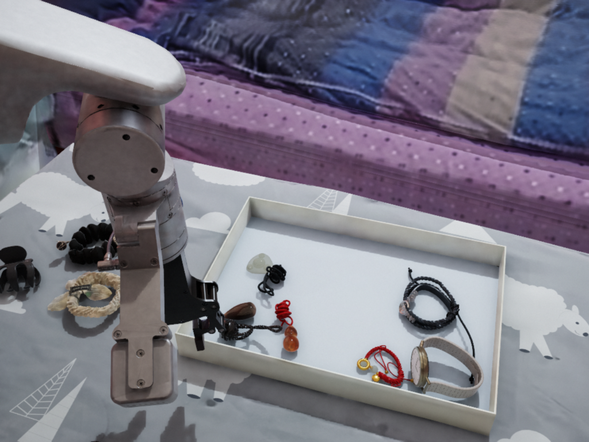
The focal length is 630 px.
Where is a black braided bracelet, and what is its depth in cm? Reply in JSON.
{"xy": [432, 325], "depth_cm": 70.6}
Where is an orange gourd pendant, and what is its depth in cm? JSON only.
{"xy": [279, 312], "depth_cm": 70.8}
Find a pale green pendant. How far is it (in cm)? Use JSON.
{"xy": [259, 260], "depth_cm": 77.1}
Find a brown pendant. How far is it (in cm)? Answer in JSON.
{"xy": [243, 309], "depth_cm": 71.1}
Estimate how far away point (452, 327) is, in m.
0.711
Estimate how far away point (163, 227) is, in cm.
47.8
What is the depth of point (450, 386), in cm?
62.5
